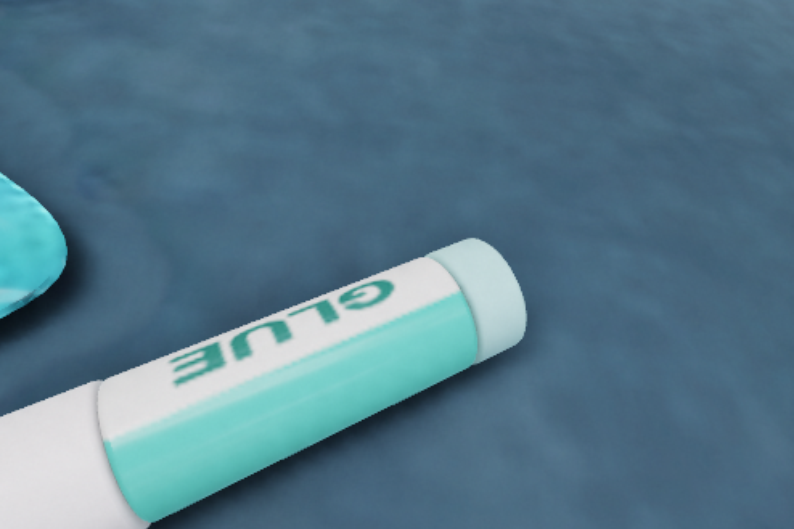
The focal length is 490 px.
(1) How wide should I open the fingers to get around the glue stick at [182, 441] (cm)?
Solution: 2.2 cm
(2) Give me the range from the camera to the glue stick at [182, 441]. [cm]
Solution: 6.9 cm
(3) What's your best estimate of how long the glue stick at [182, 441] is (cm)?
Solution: 6.9 cm
